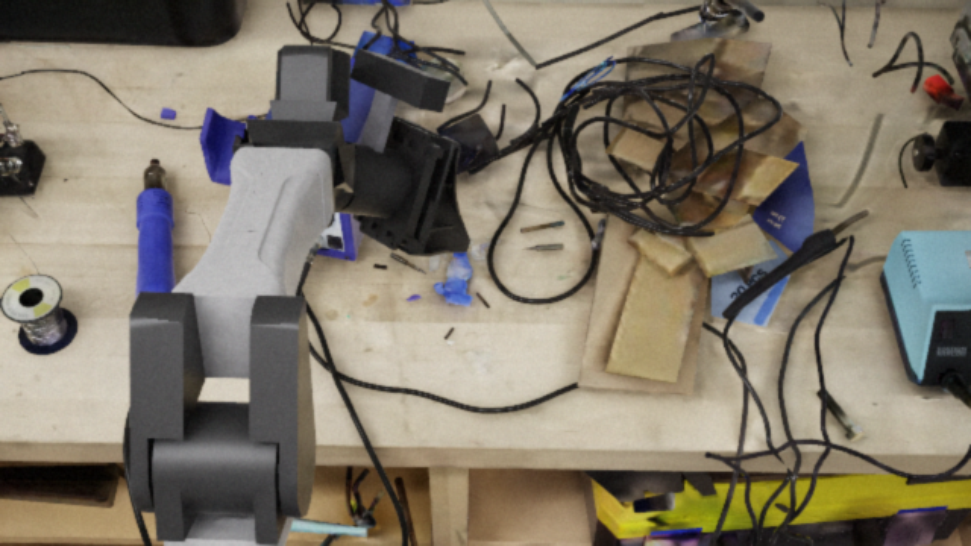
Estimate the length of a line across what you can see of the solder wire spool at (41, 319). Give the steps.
Actual size: about 7.8 cm
Opposite edges: (20, 277), (57, 351)
Apparent size = sqrt((57 - 20)^2 + (351 - 277)^2) = 83 px
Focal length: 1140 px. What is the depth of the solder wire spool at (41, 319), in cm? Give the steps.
Depth = focal length * actual size / apparent size = 1140 * 7.8 / 83 = 107.1 cm
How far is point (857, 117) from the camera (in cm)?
128.6
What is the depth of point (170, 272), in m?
1.097
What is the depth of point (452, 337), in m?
1.099
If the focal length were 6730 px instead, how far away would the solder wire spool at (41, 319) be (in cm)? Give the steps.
Depth = focal length * actual size / apparent size = 6730 * 7.8 / 83 = 632.5 cm
